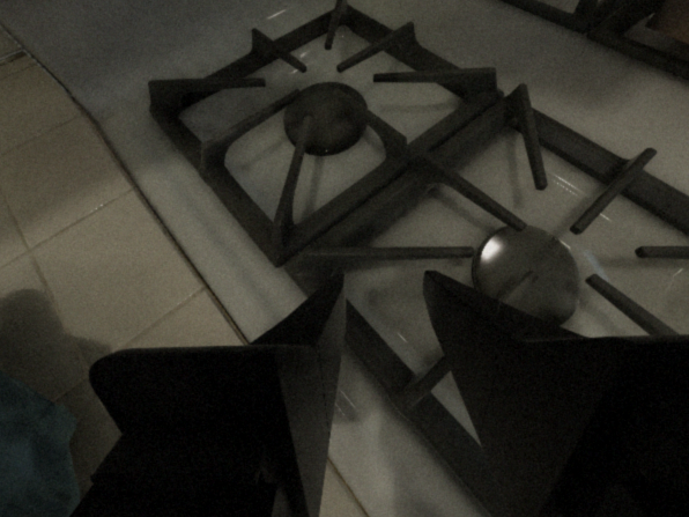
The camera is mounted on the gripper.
How far off is the stove burner grate at (x=517, y=110) from pixel (x=236, y=112)? Tell me briefly.
Answer: Straight line: 26.7 cm.
Need the farther of pixel (x=316, y=334) and the stove burner grate at (x=517, y=110) from the camera. Tell me briefly.
Answer: I think the stove burner grate at (x=517, y=110).
Where along the depth axis is pixel (x=247, y=32), counting from the camera? Tell me briefly.
Answer: Close to 30.7 cm.
What distance is pixel (x=247, y=30) from the camera at? Tell me briefly.
Answer: It's 30.7 cm away.
quick check: pixel (x=650, y=385) or pixel (x=384, y=44) closer to cam? Tell me briefly.
Answer: That would be pixel (x=650, y=385).
